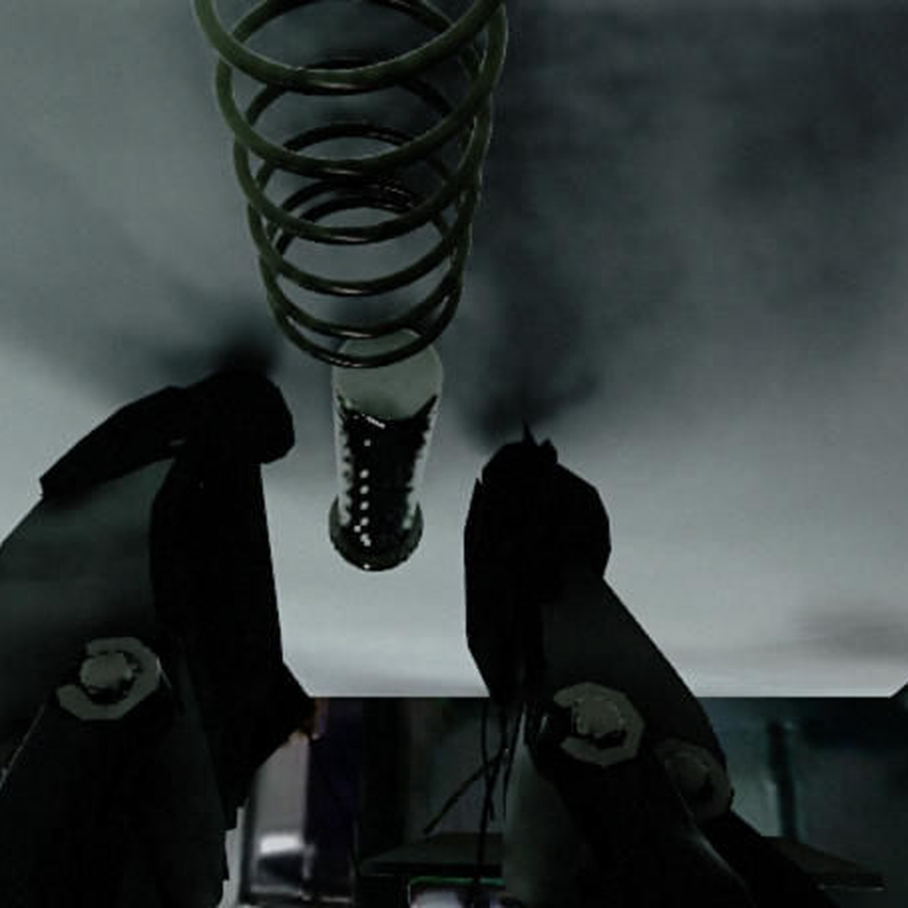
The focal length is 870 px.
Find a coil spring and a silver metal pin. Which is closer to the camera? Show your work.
Coil spring: at (429, 56), depth ≈ 3.9 cm
Silver metal pin: at (371, 425), depth ≈ 9.1 cm
Comparison: 3.9 < 9.1
Closer to the camera: coil spring
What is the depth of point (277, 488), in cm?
15.7
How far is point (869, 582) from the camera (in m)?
0.22
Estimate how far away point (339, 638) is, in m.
0.37
